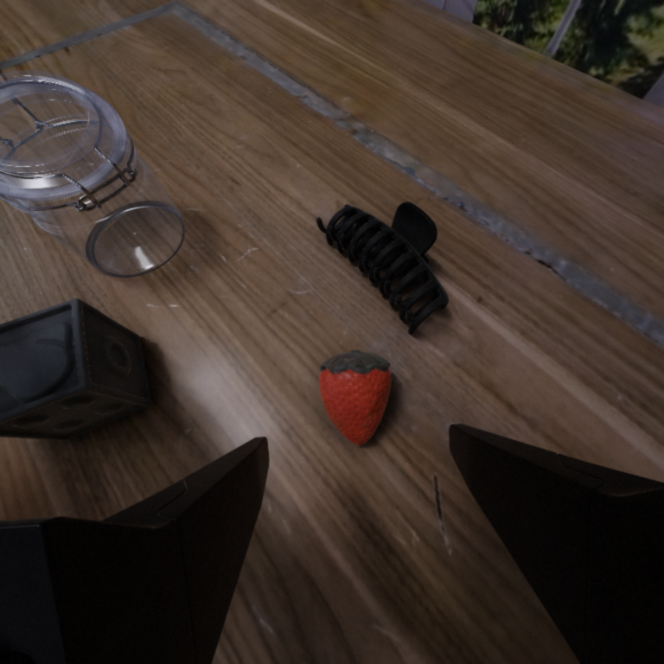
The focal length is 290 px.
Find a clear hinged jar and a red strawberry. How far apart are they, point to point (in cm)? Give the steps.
Clear hinged jar: at (98, 198), depth ≈ 16.7 cm
Red strawberry: at (355, 386), depth ≈ 15.1 cm
Gap across the image ≈ 18.3 cm
Depth gap = 16.7 - 15.1 = 1.6 cm
Straight-line distance = sqrt(gap across the image^2 + depth gap^2) = sqrt(18.3^2 + 1.6^2) = 18.4 cm
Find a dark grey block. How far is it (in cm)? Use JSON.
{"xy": [67, 392], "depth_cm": 13.6}
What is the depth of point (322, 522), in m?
0.16
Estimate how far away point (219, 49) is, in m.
0.36
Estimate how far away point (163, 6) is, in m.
0.41
